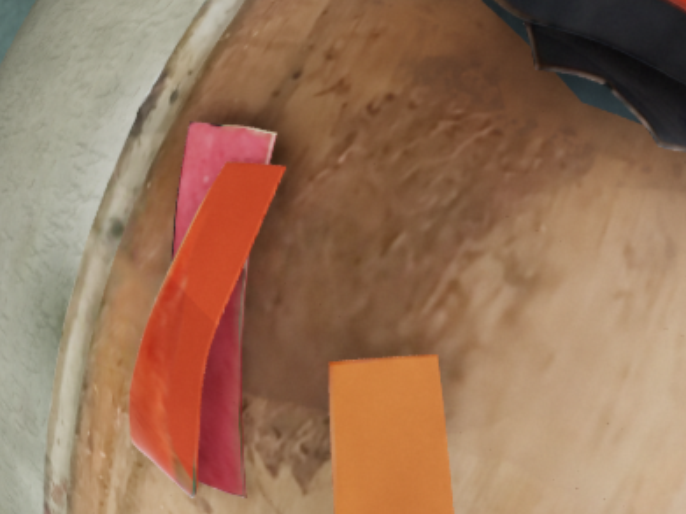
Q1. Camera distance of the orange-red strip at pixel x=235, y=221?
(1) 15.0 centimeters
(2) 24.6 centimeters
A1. 1

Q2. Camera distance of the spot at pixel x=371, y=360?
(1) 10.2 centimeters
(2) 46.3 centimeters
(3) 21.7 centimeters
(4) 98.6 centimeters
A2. 1

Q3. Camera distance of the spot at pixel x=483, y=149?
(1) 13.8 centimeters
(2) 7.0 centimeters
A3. 1

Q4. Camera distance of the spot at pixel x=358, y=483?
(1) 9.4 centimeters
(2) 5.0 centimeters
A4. 1

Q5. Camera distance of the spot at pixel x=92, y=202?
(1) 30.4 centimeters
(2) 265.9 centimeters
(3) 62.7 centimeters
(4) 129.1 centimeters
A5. 4

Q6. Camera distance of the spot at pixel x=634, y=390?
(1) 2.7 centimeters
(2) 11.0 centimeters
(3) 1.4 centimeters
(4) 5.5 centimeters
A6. 2

